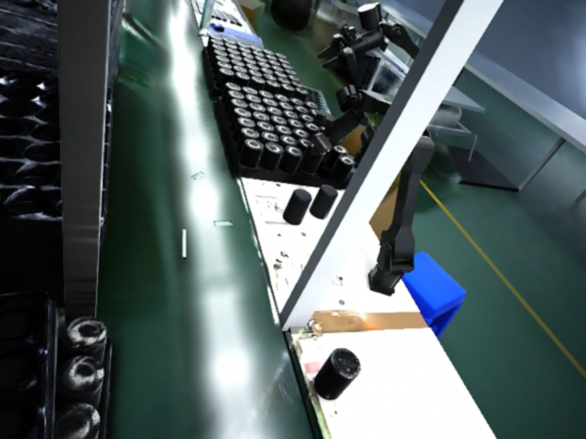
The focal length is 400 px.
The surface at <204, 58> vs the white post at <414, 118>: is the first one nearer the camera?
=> no
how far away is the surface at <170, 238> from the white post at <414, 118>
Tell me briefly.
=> Estimated: 64.1 centimeters.
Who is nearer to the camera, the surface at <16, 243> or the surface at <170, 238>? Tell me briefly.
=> That would be the surface at <16, 243>.
